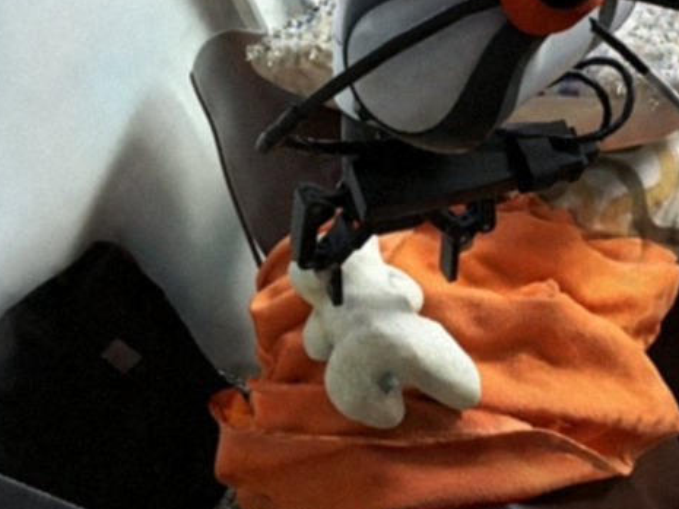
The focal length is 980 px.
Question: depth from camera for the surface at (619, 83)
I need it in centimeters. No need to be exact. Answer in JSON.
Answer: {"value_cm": 89}

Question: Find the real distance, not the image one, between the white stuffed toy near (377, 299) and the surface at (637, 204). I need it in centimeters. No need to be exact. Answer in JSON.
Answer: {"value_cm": 38}

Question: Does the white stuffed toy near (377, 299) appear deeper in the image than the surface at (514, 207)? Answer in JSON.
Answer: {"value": false}

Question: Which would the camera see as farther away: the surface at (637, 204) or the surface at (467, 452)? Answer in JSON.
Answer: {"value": "surface at (637, 204)"}

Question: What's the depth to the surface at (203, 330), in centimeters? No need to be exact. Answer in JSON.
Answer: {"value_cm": 153}

